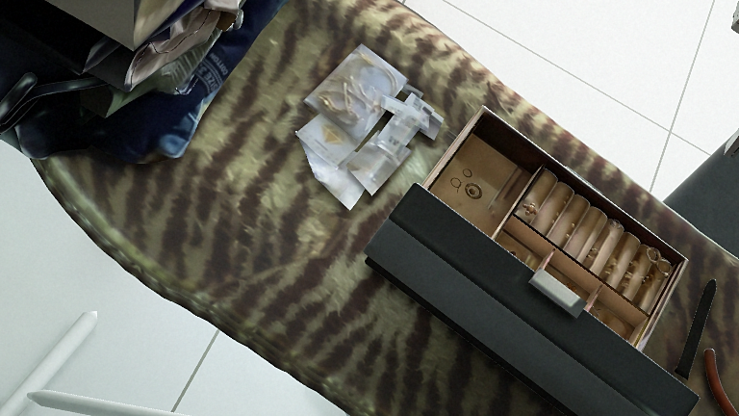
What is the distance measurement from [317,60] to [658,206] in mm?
310

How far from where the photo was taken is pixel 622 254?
3.234 ft

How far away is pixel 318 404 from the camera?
5.990 feet

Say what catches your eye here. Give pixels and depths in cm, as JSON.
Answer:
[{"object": "translucent packet", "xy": [398, 138], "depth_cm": 101.7}, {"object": "jewellery box", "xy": [474, 271], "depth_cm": 75.9}, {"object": "black strap", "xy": [707, 302], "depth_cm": 105.1}, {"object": "white packet", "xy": [322, 170], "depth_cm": 98.0}, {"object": "clear packet", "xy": [369, 164], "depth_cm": 99.6}, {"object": "pliers", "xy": [710, 359], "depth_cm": 101.7}]

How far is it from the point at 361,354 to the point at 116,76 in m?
0.256

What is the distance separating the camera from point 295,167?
97.7cm

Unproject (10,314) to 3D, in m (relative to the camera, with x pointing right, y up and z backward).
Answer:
(-0.478, -0.141, -1.734)

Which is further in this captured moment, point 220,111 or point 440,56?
point 440,56

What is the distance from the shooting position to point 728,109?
7.953 ft

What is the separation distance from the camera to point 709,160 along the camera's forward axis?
4.621 ft

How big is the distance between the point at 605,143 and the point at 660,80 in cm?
21.6

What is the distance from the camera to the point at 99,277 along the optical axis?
5.927 feet

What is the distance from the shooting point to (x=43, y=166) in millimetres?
915

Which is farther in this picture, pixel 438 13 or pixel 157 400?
pixel 438 13

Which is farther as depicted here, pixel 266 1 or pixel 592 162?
pixel 592 162

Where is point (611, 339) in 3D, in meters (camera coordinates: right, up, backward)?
(0.141, -0.077, -0.761)

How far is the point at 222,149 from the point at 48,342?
33.97 inches

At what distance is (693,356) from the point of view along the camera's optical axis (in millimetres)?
1021
